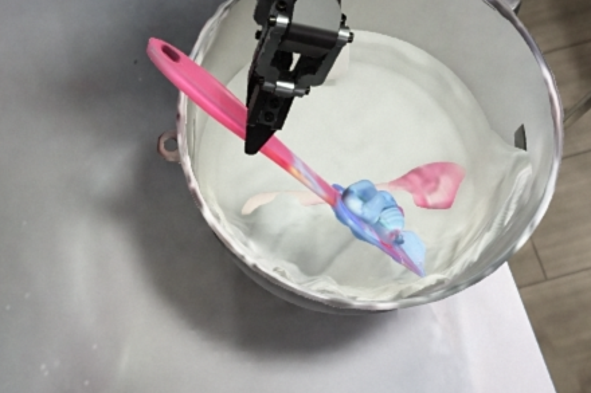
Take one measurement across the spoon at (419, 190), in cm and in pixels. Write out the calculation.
Physical span: about 3.2 cm
Edges: (419, 166), (419, 206)
Apparent span = 206 - 166 = 40 px
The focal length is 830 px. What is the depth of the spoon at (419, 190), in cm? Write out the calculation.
Depth = focal length * physical span / apparent span = 830 * 3.2 / 40 = 66.4 cm
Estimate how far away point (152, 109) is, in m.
0.747
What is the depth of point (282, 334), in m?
0.694
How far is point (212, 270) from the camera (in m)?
0.709
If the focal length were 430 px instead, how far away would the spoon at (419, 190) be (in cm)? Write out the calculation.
Depth = focal length * physical span / apparent span = 430 * 3.2 / 40 = 34.4 cm
